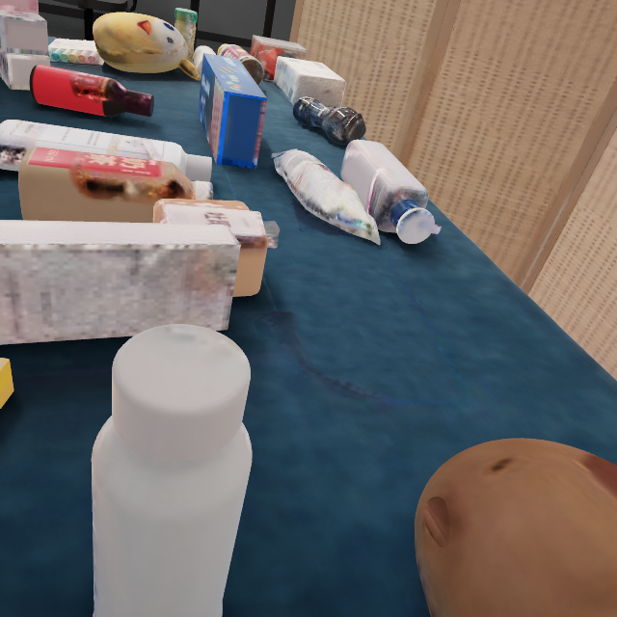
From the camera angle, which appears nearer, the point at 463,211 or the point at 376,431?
the point at 376,431

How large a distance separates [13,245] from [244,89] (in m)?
0.42

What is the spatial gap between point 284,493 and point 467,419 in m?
0.15

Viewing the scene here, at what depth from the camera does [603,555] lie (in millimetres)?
177

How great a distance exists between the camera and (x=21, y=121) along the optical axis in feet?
1.79

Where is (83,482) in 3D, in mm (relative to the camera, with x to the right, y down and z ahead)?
(-114, 88, 264)

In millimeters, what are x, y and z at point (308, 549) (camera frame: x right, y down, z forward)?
(0, 120, 259)

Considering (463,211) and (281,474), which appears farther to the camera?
(463,211)

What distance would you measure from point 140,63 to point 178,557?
0.96 m

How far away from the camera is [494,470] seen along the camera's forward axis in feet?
0.71

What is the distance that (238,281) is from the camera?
415mm

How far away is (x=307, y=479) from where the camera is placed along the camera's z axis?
294 millimetres

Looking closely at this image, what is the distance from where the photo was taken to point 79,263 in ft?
1.04

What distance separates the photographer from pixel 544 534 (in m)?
0.19

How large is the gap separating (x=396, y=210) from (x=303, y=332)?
220 millimetres

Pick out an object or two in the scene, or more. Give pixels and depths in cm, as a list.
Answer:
- blue cookie box [220,108]: 63.6 cm
- red bottle [71,83]: 68.1 cm
- yellow plush toy [150,35]: 90.2 cm
- white snack bag [329,192]: 57.4 cm
- dark hourglass-shaped container [309,111]: 86.1 cm

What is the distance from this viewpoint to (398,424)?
13.57 inches

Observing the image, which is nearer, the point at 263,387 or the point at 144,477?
the point at 144,477
